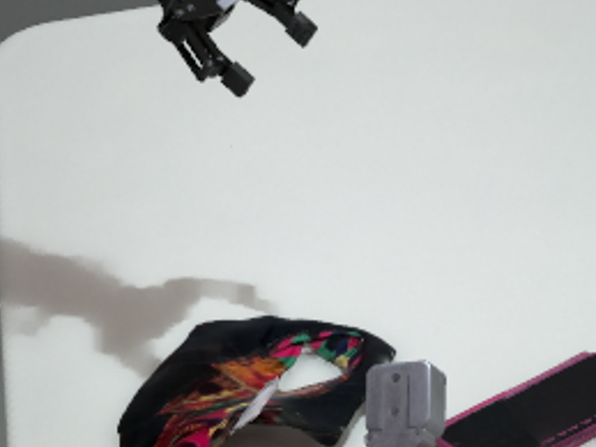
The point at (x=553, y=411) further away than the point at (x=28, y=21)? no
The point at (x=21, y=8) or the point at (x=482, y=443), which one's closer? the point at (x=482, y=443)
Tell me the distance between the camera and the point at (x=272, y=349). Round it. approx. 3.3 m
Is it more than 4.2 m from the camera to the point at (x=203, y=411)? no
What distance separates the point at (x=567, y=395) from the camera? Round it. approx. 3.2 m
